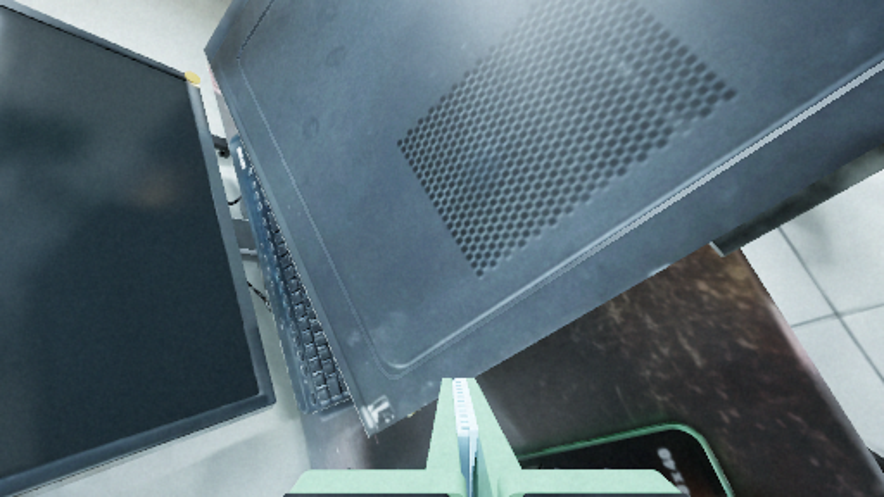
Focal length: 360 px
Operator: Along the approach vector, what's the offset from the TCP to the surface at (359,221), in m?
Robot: 0.130 m more.
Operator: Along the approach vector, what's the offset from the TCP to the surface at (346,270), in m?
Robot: 0.138 m more.
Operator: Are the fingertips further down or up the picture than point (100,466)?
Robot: In the picture, the fingertips appear further up.
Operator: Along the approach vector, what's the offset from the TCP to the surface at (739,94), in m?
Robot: 0.017 m more.
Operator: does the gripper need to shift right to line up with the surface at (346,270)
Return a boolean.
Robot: false
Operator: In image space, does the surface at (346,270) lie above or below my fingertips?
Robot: The surface at (346,270) appears above the fingertips in the picture.
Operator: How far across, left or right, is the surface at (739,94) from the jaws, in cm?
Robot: Close to 12.6 cm to the right.
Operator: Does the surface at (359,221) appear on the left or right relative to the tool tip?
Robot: Left for the surface at (359,221).
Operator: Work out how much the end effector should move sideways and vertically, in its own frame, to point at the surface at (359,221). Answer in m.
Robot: Shift 0.067 m to the left and 0.091 m up.
